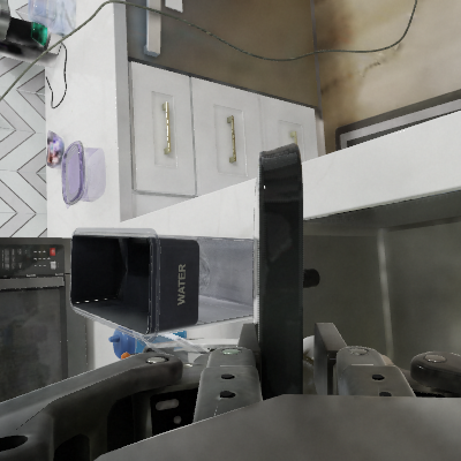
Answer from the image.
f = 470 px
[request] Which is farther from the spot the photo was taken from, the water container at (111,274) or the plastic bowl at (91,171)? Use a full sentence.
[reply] Measured from the camera, the farther of the water container at (111,274) and the plastic bowl at (91,171) is the plastic bowl.
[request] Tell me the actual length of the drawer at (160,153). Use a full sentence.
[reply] The maximum extent of the drawer at (160,153) is roughly 0.37 m.
